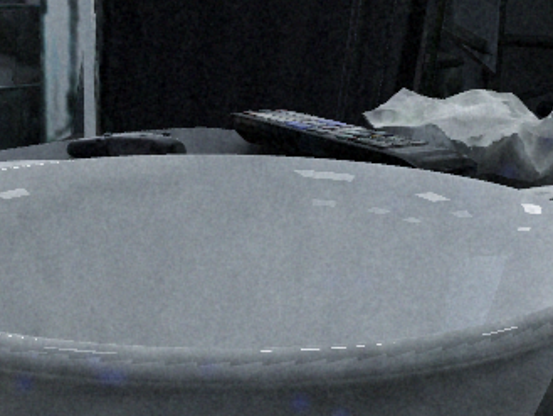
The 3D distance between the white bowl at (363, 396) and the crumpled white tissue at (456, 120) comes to 48.7 cm.
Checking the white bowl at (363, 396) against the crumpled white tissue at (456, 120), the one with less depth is the white bowl.
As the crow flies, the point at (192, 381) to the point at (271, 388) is 1.0 cm.
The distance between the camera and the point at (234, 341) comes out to 24.0 cm.
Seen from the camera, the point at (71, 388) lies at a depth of 11.7 cm.
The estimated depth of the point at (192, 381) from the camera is 11.1 cm.
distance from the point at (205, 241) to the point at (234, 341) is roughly 2.6 cm
